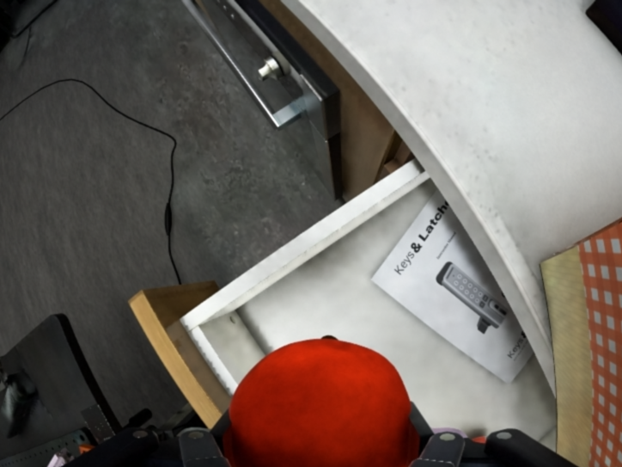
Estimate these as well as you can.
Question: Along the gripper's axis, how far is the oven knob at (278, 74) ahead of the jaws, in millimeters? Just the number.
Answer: 214

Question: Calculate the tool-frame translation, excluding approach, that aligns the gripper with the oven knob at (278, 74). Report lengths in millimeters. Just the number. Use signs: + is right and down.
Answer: [-63, -332]

